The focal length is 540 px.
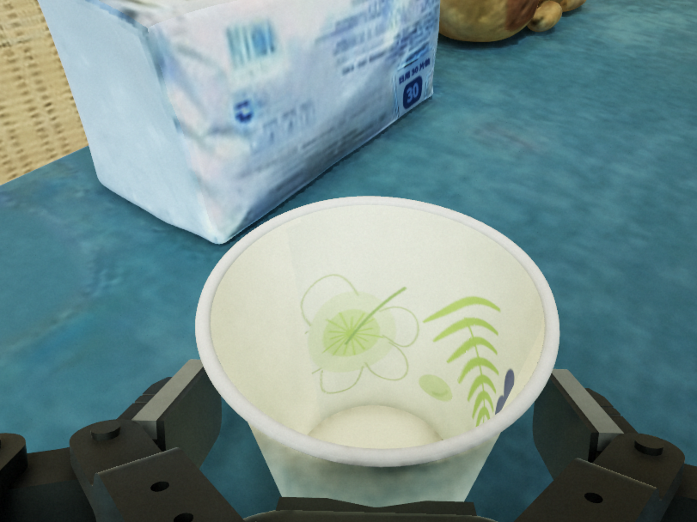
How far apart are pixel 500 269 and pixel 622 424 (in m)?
0.044

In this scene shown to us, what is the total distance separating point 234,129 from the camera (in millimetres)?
233

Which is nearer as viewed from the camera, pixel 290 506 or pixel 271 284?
pixel 290 506

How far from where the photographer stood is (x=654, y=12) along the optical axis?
52.7cm

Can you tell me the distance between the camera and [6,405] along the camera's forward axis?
0.622 ft

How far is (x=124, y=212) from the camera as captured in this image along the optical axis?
0.904 feet

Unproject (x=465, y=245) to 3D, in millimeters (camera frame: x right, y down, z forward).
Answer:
(29, -4, 132)

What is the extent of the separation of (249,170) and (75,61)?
0.087 m

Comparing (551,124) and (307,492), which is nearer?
(307,492)

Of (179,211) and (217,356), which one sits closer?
(217,356)

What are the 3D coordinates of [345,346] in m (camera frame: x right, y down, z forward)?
(-0.001, 0.026, 0.163)

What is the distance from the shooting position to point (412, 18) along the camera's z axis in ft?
1.009

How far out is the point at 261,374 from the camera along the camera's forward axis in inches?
5.51

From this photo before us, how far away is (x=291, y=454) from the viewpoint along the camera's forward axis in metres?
0.098

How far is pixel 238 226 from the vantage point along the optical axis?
10.02 inches

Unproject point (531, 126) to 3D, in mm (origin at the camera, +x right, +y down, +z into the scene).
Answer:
(118, -87, 342)

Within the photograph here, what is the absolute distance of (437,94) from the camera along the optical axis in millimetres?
381

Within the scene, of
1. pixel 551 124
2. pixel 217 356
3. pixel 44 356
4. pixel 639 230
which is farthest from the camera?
pixel 551 124

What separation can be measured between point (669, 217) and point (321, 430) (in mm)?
210

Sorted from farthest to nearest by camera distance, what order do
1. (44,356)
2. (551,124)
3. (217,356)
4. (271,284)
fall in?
(551,124) > (44,356) > (271,284) > (217,356)

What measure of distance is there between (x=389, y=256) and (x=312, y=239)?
0.071 feet

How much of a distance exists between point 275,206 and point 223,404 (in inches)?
4.51

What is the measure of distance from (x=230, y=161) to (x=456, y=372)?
0.459ft
